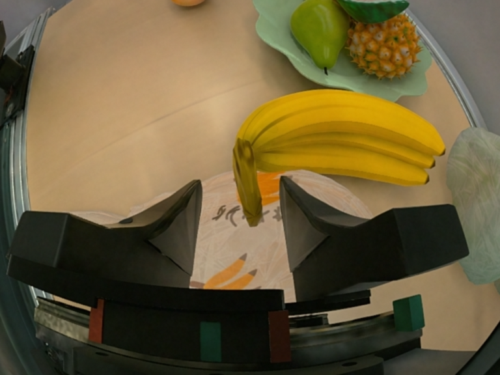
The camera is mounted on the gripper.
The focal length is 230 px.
distance gripper fingertips→the pineapple? Report lengths in millimeters.
204
remaining fingertip advance to the green fruit near [324, 24]? Report lengths in millimeters.
168
How far away is the point at [110, 30] from the hand's fingertips? Report lengths in millimeters.
376
Would you say the green fruit near [324, 24] is left or right of the gripper?
right
how far left or right do the fingers have to go to be in line with the point at [410, 30]
Report lengths in millimeters. Count right as positive.
184
